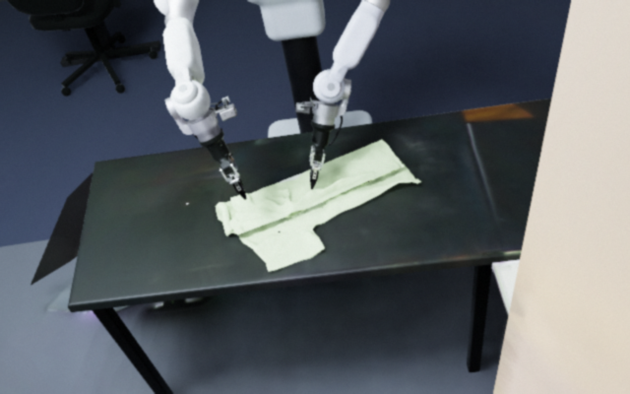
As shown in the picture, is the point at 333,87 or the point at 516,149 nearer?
the point at 333,87

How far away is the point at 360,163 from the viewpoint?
1.86 metres

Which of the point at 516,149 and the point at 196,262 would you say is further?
the point at 516,149

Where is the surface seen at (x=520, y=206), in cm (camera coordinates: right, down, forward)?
(56.8, 2.6, 167.8)

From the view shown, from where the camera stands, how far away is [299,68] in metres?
2.21

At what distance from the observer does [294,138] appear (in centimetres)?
200.4

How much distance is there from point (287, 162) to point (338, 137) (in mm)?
187

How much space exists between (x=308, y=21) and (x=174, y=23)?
60.0 cm

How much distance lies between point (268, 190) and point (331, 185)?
0.639ft

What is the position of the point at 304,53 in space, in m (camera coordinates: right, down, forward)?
(-0.037, -0.511, 2.165)

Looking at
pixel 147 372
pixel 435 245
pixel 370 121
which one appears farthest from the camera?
pixel 370 121

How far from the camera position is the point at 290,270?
5.376 feet

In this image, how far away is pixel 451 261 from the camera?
1.59 metres

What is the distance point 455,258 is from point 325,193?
1.399ft

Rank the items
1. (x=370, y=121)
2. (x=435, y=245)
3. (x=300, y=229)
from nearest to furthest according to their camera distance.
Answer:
(x=435, y=245) → (x=300, y=229) → (x=370, y=121)

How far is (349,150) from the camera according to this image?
1.93 meters

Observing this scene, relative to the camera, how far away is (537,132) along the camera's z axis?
1.86 meters

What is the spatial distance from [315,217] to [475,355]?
0.78 meters

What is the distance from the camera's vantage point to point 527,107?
76.50 inches

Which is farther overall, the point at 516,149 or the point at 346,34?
the point at 516,149

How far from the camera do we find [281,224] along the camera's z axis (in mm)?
1753

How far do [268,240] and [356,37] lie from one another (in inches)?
23.98

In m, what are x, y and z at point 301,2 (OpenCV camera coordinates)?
(-0.044, -0.641, 1.998)
